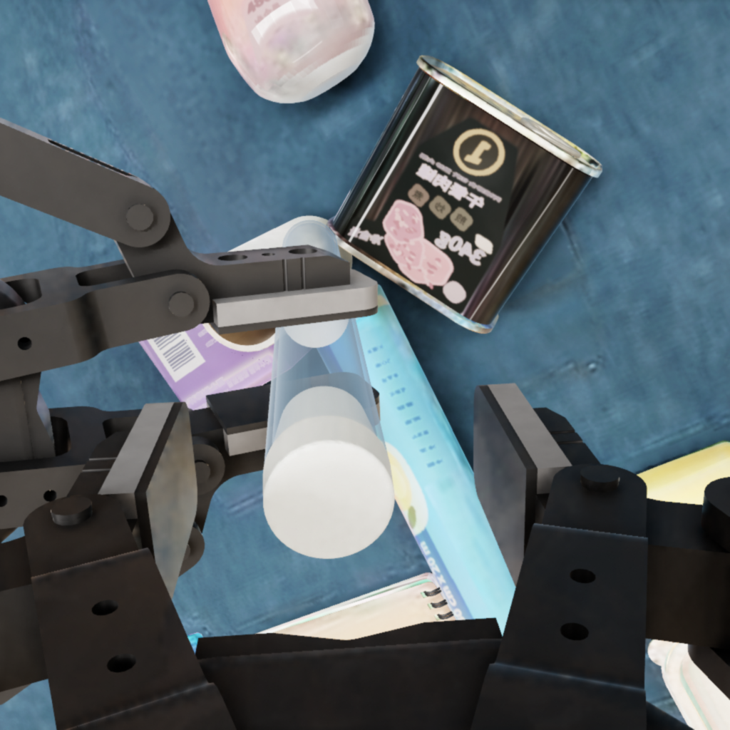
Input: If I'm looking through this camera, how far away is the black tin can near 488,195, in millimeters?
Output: Around 382 millimeters.
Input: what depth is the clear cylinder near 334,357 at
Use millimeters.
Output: About 163 millimeters.
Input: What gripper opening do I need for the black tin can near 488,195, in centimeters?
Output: 9.1 centimeters wide.
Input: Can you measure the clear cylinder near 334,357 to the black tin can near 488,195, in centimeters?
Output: My estimate is 23.9 centimeters.
